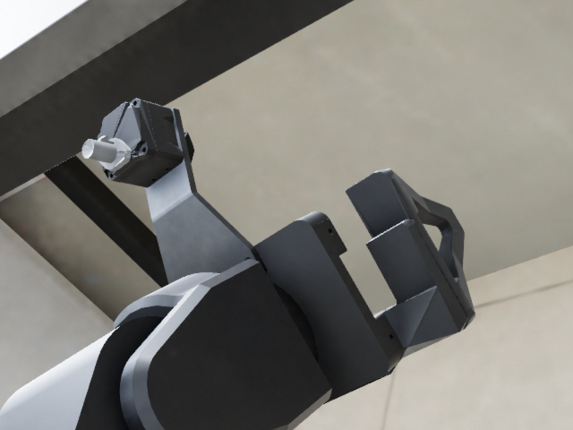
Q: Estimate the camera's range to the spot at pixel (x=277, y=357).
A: approx. 0.32 m
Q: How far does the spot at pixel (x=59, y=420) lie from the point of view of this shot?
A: approx. 0.27 m
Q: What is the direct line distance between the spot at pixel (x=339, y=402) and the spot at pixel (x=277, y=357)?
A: approx. 1.16 m
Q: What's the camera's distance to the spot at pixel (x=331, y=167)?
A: approx. 1.36 m
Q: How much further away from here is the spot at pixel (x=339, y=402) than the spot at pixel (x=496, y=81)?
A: approx. 0.24 m
